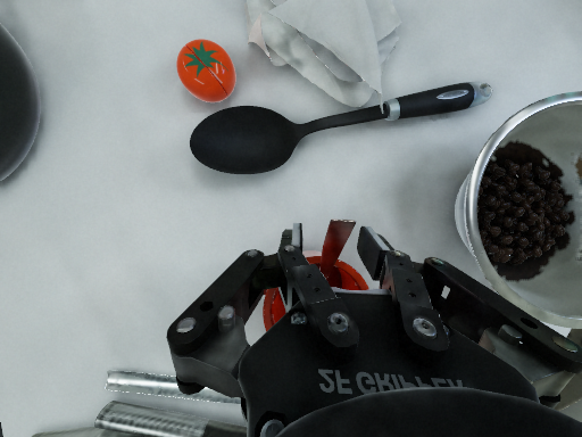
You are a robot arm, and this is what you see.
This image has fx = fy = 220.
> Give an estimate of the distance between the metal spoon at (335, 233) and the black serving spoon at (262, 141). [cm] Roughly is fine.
Approximately 17 centimeters.
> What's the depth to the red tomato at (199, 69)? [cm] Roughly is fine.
It's 22 centimeters away.
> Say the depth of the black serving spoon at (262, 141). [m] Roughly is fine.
Looks like 0.26 meters.
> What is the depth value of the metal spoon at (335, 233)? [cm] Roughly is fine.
I'd estimate 14 centimeters.
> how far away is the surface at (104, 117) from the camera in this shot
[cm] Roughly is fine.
Approximately 27 centimeters.
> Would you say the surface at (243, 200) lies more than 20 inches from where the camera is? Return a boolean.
False
